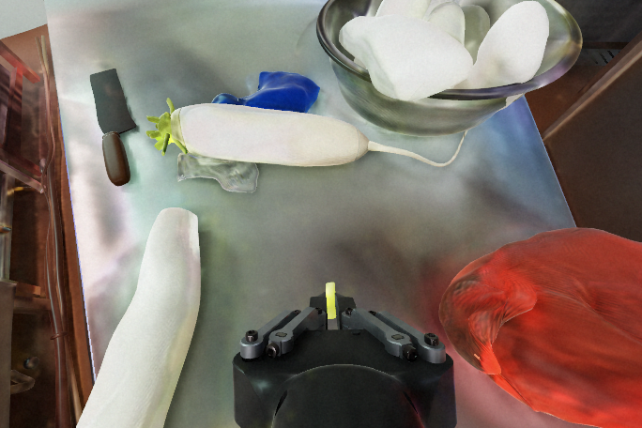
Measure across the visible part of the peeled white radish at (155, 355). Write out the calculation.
True size ~ 6.5 cm
Edge pixels: (111, 338), (182, 366)
Apparent size = sqrt((182 - 111)**2 + (366 - 338)**2) = 76 px
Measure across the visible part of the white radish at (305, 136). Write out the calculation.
True size ~ 6.6 cm
Edge pixels: (302, 165), (308, 113)
Apparent size = sqrt((308 - 302)**2 + (165 - 113)**2) = 52 px
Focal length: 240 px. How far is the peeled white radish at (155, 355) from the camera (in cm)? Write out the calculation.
Distance from the camera = focal length * true size / apparent size = 240 * 6.5 / 76 = 20.5 cm
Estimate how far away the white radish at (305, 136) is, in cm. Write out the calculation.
Distance from the camera = focal length * true size / apparent size = 240 * 6.6 / 52 = 30.5 cm
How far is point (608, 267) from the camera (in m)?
0.170
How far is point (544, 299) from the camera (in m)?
0.171
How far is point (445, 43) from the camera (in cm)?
19.4
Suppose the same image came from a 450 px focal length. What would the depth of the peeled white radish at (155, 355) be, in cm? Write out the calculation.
Distance from the camera = focal length * true size / apparent size = 450 * 6.5 / 76 = 38.5 cm
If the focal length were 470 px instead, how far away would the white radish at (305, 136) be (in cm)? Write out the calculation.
Distance from the camera = focal length * true size / apparent size = 470 * 6.6 / 52 = 59.7 cm
